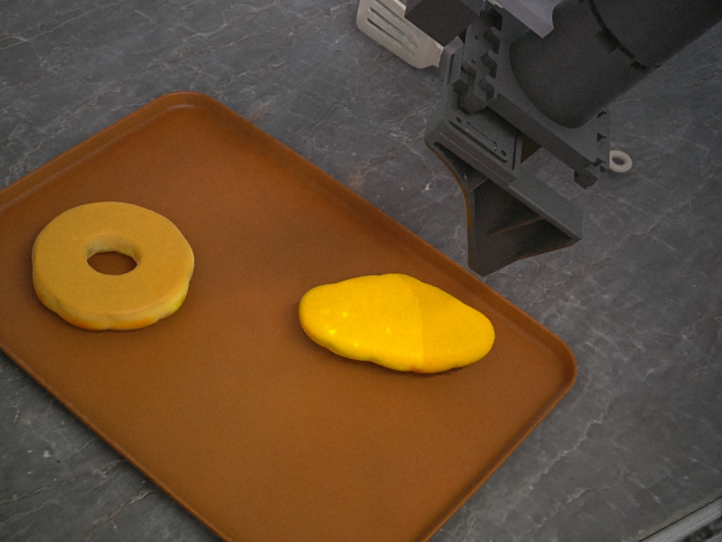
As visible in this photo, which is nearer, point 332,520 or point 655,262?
point 332,520

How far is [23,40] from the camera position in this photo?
99.7cm

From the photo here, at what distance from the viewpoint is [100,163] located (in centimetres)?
91.4

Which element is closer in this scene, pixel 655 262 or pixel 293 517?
pixel 293 517

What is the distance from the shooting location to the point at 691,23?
0.59 metres

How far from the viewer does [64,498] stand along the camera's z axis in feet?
2.40

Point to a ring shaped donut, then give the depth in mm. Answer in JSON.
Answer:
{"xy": [63, 275], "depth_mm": 807}

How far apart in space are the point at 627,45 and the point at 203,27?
511 millimetres

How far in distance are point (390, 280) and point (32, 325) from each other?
0.758 ft

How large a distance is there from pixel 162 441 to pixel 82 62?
36.3 centimetres

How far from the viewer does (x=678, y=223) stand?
37.95 inches

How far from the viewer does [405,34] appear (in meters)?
1.07

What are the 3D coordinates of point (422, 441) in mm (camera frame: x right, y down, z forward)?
(38, 106, 790)

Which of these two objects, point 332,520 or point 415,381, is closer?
point 332,520

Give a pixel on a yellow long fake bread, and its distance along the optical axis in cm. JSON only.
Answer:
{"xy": [390, 314], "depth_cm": 80.8}

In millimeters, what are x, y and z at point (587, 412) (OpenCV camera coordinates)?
(147, 92, 831)

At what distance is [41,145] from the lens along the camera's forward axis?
92.2 cm

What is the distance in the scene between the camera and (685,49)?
1119 millimetres

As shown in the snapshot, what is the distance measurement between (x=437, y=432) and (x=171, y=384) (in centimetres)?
16.9
